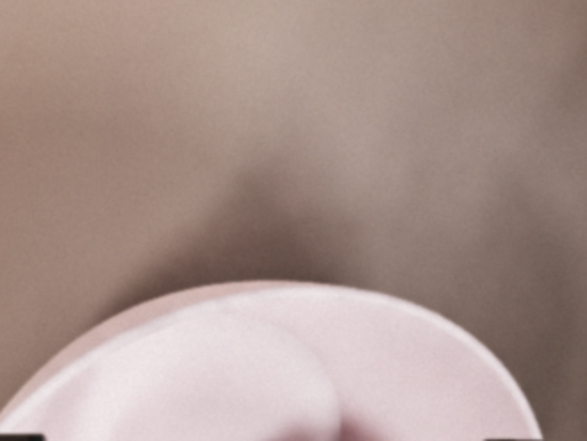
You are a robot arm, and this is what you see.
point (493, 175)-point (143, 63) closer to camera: point (143, 63)
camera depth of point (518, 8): 0.204 meters
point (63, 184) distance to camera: 0.180 meters
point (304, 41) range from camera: 0.189 meters
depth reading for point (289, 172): 0.197 meters
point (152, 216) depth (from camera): 0.189 meters
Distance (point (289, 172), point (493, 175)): 0.048 meters
